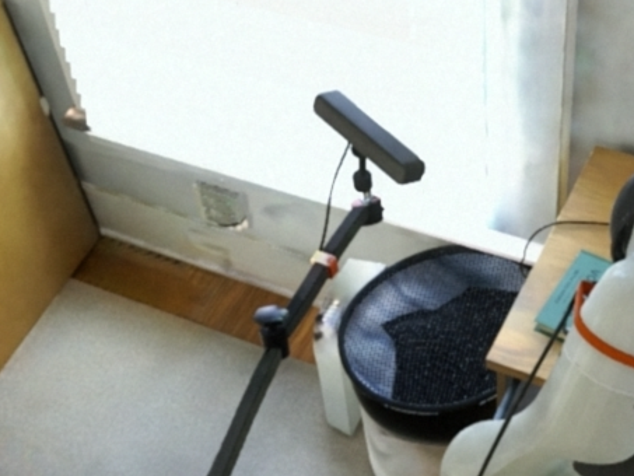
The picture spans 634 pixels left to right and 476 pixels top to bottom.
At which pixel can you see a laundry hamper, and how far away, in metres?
(412, 462), 2.435 metres

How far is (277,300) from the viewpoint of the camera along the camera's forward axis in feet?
9.828

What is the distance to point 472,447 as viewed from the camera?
135.5 centimetres

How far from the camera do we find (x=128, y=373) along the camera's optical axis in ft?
9.517

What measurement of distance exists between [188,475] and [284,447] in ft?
0.691

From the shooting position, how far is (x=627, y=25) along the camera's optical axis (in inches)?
77.95

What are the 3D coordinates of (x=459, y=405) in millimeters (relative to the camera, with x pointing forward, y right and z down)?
(2209, 244, 286)

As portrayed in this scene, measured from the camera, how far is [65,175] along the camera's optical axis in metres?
2.979

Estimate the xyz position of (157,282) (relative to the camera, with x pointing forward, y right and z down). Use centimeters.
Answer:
(307.0, -37.9, 10.5)

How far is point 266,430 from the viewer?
2763 millimetres

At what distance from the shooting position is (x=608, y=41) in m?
2.020

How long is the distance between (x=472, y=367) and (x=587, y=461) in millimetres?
1055

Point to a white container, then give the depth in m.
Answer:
(339, 384), 2.584 m

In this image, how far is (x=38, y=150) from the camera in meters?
2.862
